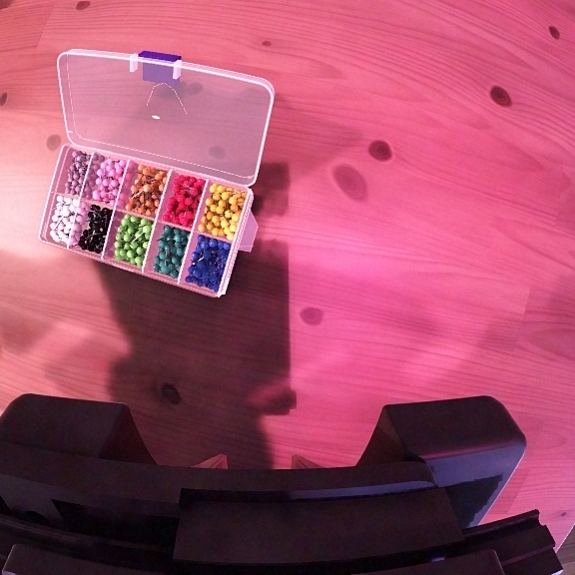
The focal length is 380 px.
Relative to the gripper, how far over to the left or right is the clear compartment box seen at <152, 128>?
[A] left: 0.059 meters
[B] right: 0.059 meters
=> A
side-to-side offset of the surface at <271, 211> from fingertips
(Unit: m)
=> right: 0.006 meters
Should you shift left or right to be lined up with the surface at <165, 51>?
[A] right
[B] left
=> B
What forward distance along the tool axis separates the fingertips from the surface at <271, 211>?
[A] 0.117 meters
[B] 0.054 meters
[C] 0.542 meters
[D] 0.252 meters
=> A
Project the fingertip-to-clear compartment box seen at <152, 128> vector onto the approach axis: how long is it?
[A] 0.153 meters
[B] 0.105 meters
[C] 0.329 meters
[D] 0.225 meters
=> B
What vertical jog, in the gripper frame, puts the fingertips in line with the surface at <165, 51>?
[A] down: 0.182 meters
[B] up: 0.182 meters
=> B
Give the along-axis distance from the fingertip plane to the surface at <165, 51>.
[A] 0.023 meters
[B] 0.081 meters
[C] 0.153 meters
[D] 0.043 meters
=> C
